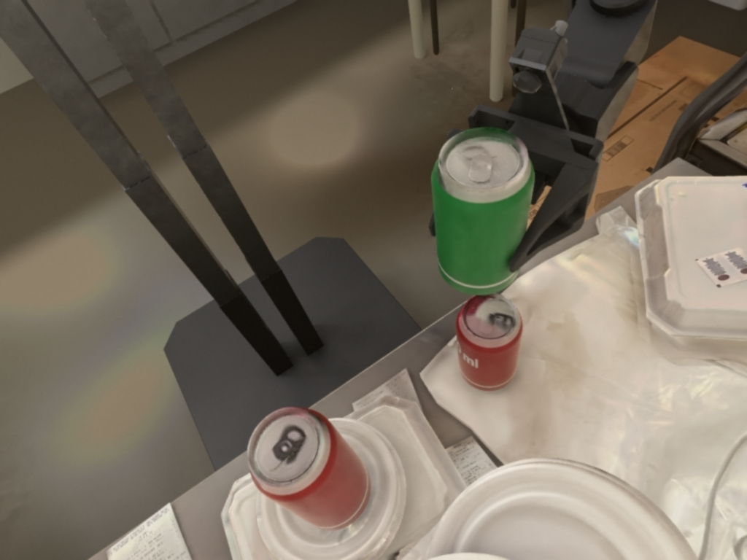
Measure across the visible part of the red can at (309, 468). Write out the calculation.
Real size ≈ 6.4 cm
Opposite edges: (272, 500), (344, 440)
Size in pixels = √((344 − 272)² + (500 − 440)²) = 94 px
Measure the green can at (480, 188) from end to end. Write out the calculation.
Real size ≈ 12.4 cm
Opposite edges: (463, 292), (491, 127)
Size in pixels = √((491 − 463)² + (292 − 127)²) = 167 px
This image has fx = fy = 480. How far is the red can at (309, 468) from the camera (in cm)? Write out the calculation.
Depth = focal length × real size / size in pixels = 480 × 6.4 / 94 = 32.7 cm
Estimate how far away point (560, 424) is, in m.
0.514
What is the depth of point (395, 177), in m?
1.950
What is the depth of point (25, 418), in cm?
161.1
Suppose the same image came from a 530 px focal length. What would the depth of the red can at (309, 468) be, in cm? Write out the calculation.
Depth = focal length × real size / size in pixels = 530 × 6.4 / 94 = 36.1 cm
